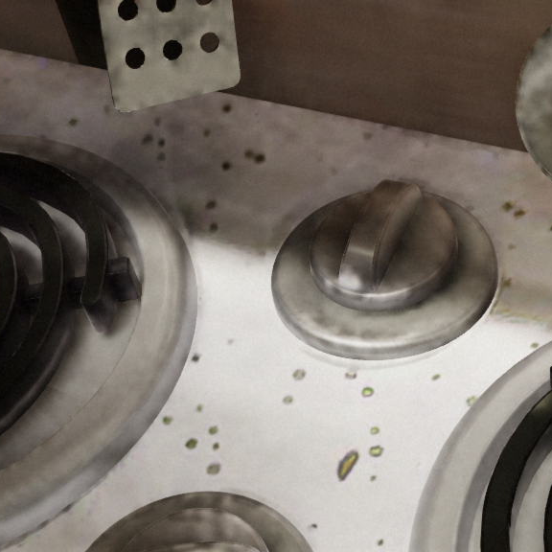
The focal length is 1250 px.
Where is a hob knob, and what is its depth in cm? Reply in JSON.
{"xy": [359, 256], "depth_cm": 28.3}
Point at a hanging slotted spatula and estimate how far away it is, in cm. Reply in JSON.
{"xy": [160, 27], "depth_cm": 25.1}
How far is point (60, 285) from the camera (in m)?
0.291
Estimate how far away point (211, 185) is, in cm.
33.3
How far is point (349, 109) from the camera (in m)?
0.343
